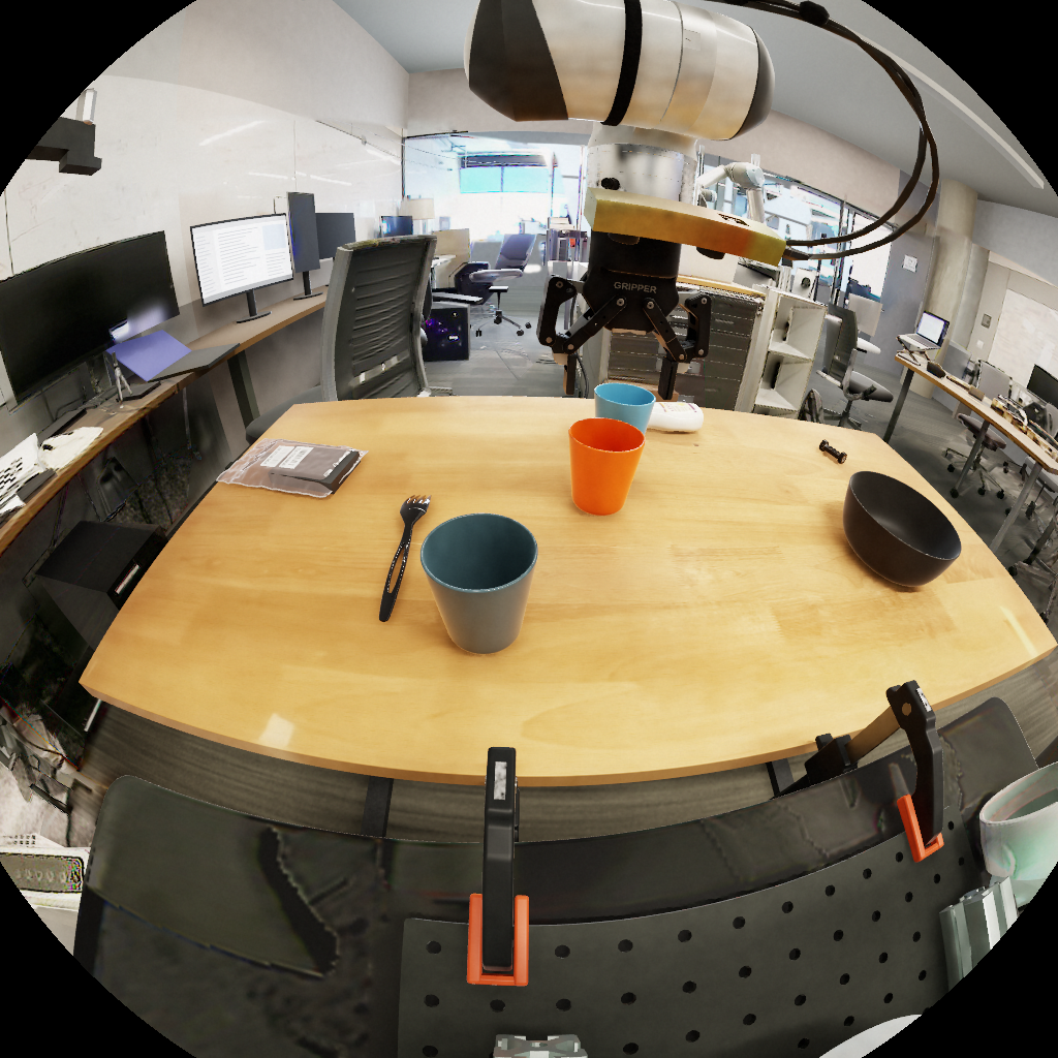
Taking its longest dimension, the dark blue cup at (x=489, y=605) measures about 9.8 cm.
The orange cup at (x=597, y=474) is approximately 6.6 cm in width.
From where the picture was taken, the white bottle at (x=667, y=413) is about 59.0 cm away.
Of the clear plastic bag at (x=317, y=466) and the orange cup at (x=597, y=474), the one farther from the camera is the clear plastic bag.
From the image, the width of the dark blue cup at (x=489, y=605) is estimated at 6.9 cm.
Of the black bowl at (x=895, y=533) and the dark blue cup at (x=489, y=605), the one farther from the camera is the black bowl.
Taking its longest dimension, the orange cup at (x=597, y=474) measures about 10.3 cm.
